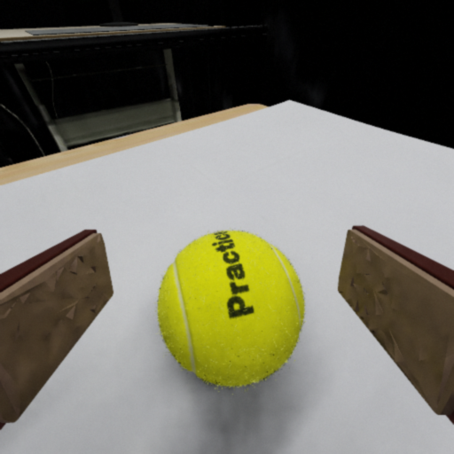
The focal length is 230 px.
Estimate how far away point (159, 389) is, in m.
0.11
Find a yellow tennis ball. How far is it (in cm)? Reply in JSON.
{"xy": [244, 293], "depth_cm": 7.6}
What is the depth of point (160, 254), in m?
0.17
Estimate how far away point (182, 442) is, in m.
0.10
